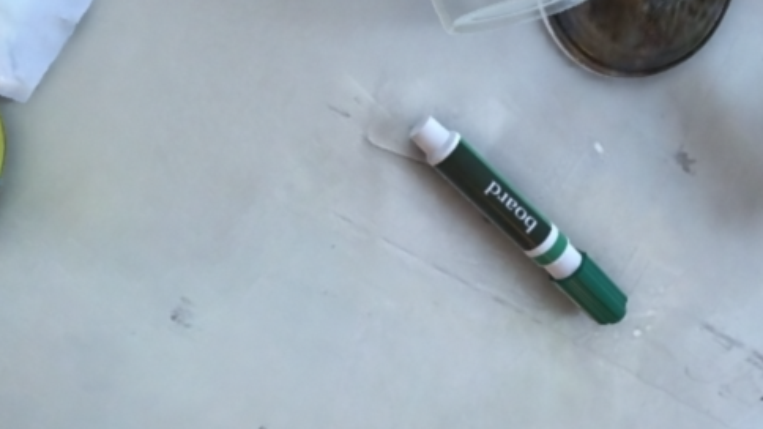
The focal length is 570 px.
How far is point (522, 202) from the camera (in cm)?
24.0
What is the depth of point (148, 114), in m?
0.233
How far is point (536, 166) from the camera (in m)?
0.257
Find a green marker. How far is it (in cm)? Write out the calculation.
Location: (451, 149)
Edges: (416, 123), (574, 271)
Apparent size = sqrt((574 - 416)^2 + (271 - 123)^2) = 216 px
Real size ≈ 9.4 cm
Depth = focal length * real size / apparent size = 570 * 9.4 / 216 = 24.8 cm
